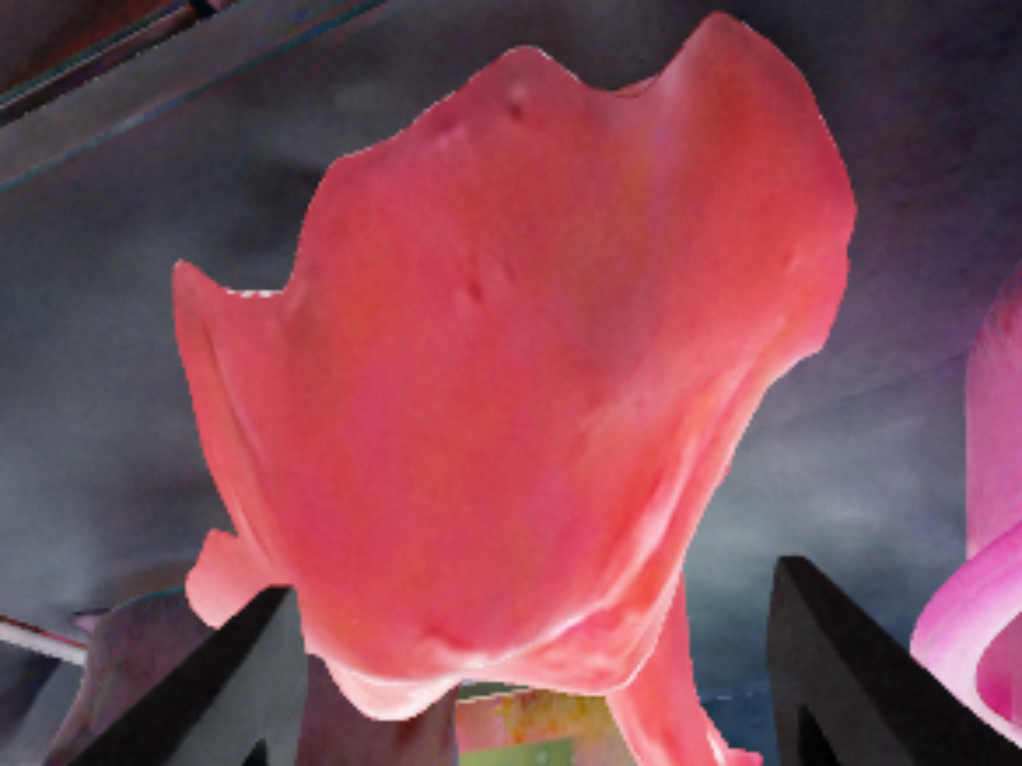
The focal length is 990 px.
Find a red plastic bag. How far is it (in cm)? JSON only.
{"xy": [411, 480], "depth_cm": 17.3}
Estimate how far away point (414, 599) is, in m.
0.173
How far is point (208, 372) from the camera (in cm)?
19.4
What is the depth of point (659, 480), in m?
0.215
